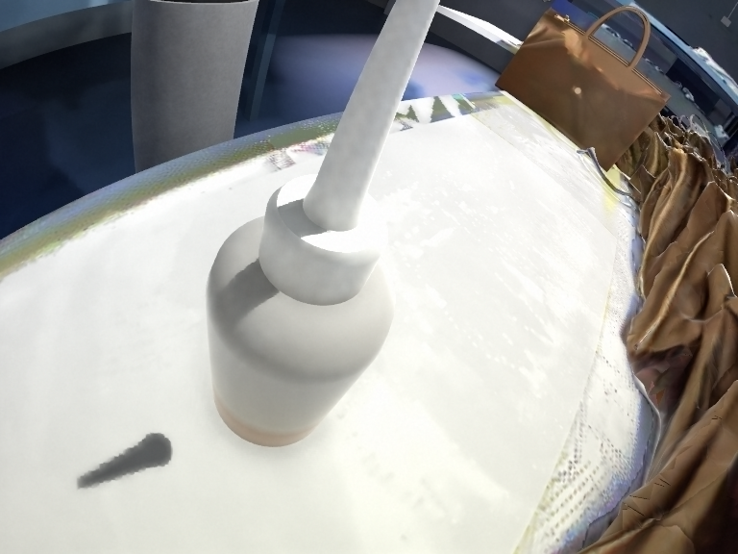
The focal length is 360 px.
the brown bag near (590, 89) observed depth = 65 centimetres
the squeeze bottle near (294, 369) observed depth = 8 centimetres
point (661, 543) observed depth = 11 centimetres
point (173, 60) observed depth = 36 centimetres
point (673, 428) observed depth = 21 centimetres
